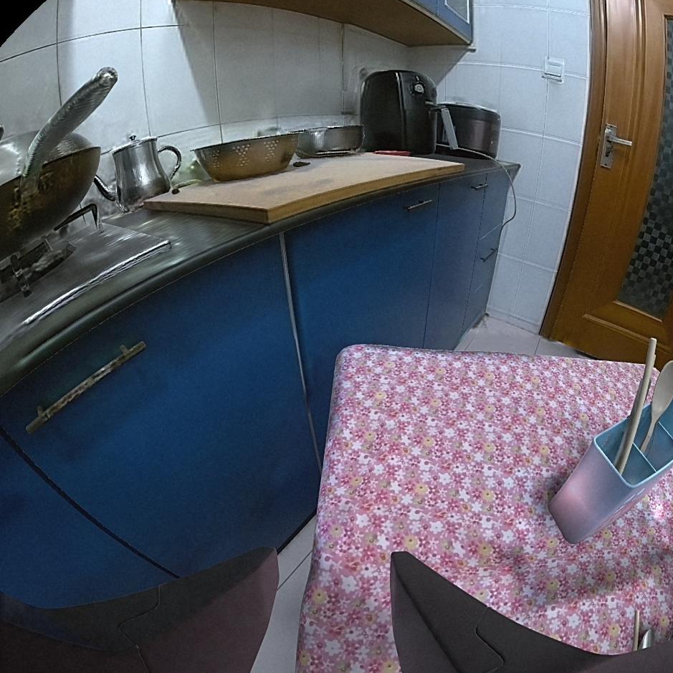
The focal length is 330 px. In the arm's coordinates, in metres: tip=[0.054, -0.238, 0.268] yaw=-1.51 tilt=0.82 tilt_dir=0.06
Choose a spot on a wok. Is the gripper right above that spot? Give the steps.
Wok: at (50, 177)
Going straight down, the gripper lands at: (358, 628)
Error right in the image ~ -0.330 m
Error up in the image ~ 0.263 m
Image right, in the arm's axes = (cos(yaw), sin(yaw)) = (cos(-1.51), sin(-1.51)) = (0.061, -0.998)
Image up, in the arm's axes = (-sin(yaw), cos(yaw)) = (0.998, 0.061)
Move = error right * image right + error up * image up = -0.330 * (0.061, -0.998) + 0.263 * (0.998, 0.061) = (0.242, 0.345) m
New position = tip + move = (0.054, -0.238) + (0.242, 0.345) = (0.296, 0.107) m
Distance to move = sqrt(0.242**2 + 0.345**2) = 0.421 m
Lined up (within 0.02 m)? 0.421 >= 0.02, so no
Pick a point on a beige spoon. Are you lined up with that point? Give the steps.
Beige spoon: at (668, 384)
Going straight down, the gripper lands at: (358, 628)
Error right in the image ~ 0.323 m
Error up in the image ~ 0.152 m
Image right, in the arm's axes = (cos(yaw), sin(yaw)) = (cos(-1.51), sin(-1.51)) = (0.061, -0.998)
Image up, in the arm's axes = (-sin(yaw), cos(yaw)) = (0.998, 0.061)
Move = error right * image right + error up * image up = 0.323 * (0.061, -0.998) + 0.152 * (0.998, 0.061) = (0.171, -0.313) m
New position = tip + move = (0.054, -0.238) + (0.171, -0.313) = (0.225, -0.551) m
Distance to move = sqrt(0.171**2 + (-0.313)**2) = 0.357 m
Lined up (within 0.02 m)? 0.357 >= 0.02, so no
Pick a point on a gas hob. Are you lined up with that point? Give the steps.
Gas hob: at (52, 277)
Going straight down, the gripper lands at: (358, 628)
Error right in the image ~ -0.367 m
Error up in the image ~ 0.248 m
Image right, in the arm's axes = (cos(yaw), sin(yaw)) = (cos(-1.51), sin(-1.51)) = (0.061, -0.998)
Image up, in the arm's axes = (-sin(yaw), cos(yaw)) = (0.998, 0.061)
Move = error right * image right + error up * image up = -0.367 * (0.061, -0.998) + 0.248 * (0.998, 0.061) = (0.225, 0.381) m
New position = tip + move = (0.054, -0.238) + (0.225, 0.381) = (0.279, 0.143) m
Distance to move = sqrt(0.225**2 + 0.381**2) = 0.442 m
Lined up (within 0.02 m)? 0.442 >= 0.02, so no
